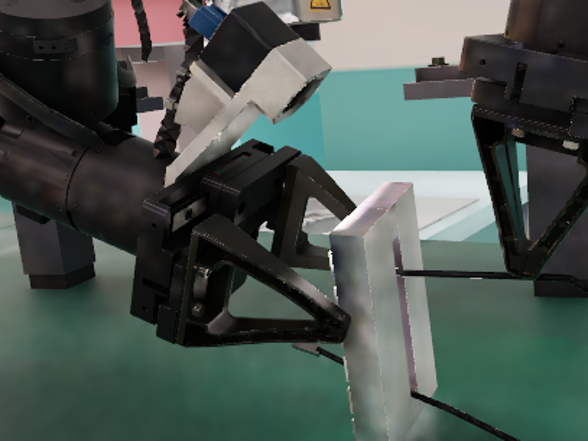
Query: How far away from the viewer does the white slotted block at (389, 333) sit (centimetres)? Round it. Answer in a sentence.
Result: The camera is 35 cm from the white slotted block at (389, 333).
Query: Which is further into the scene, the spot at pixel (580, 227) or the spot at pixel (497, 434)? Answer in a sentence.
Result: It's the spot at pixel (580, 227).
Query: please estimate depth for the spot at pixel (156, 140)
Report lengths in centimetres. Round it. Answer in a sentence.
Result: The spot at pixel (156, 140) sits about 39 cm away.
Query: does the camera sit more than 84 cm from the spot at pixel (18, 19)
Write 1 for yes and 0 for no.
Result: 0
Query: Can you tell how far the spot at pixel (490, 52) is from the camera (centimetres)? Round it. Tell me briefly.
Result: 27 cm from the camera.
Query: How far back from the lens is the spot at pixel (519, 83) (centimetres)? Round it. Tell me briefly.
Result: Depth: 31 cm.
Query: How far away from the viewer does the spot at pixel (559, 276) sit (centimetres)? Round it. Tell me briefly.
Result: Depth: 32 cm.
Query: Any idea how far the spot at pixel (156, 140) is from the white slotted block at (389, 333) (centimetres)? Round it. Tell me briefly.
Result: 15 cm or so.
